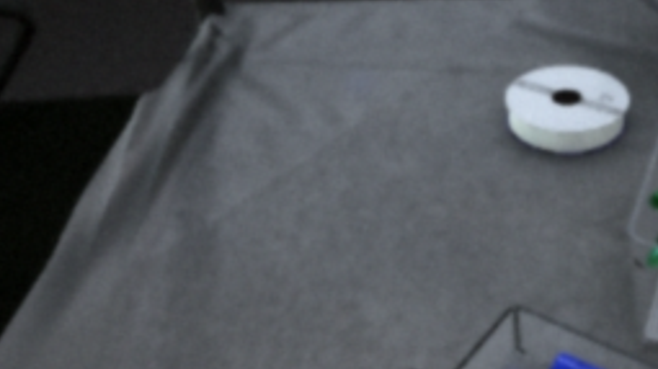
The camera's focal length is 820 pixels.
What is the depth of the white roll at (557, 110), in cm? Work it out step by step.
Real size: about 7.5 cm
Opposite edges: (508, 110), (623, 110)
Apparent size = 623 - 508 = 115 px
Distance = focal length * real size / apparent size = 820 * 7.5 / 115 = 53.5 cm
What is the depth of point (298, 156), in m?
0.56
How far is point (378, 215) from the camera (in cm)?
50.4
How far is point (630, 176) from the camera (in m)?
0.52
